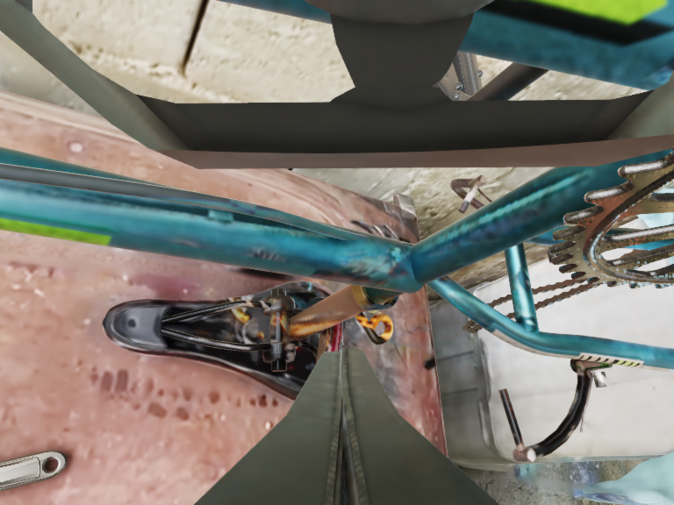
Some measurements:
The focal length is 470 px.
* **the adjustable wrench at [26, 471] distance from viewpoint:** 38.2 cm
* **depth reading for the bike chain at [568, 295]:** 60.0 cm
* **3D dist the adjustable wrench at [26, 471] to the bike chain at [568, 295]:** 60.6 cm
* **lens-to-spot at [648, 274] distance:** 19.9 cm
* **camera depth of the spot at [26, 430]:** 39.8 cm
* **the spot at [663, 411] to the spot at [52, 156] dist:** 98.1 cm
